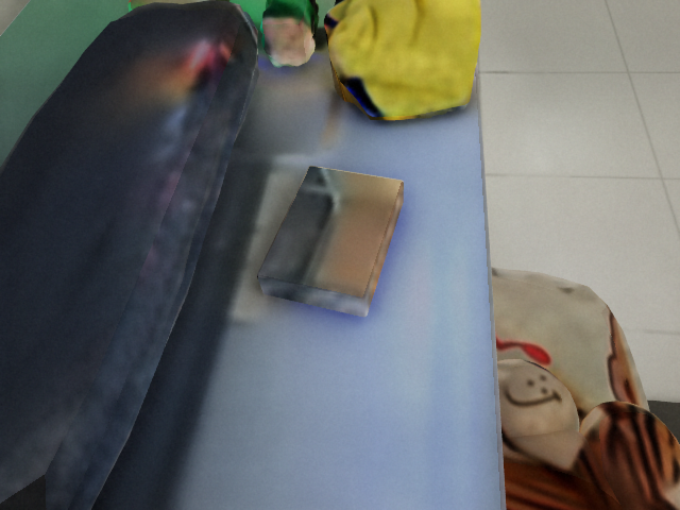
In camera coordinates, the small carton located at (352, 226) has a depth of 11.1 in.
The distance between the lens and the surface at (172, 38) is 14.3 in.
By my estimate, the surface at (329, 19) is 14.3 in from the camera.
Comparing the surface at (502, 357) with the surface at (0, 197), the object at greater depth is the surface at (502, 357).
The vector from the small carton located at (352, 226) to the surface at (516, 397) has a length of 9.2 in.
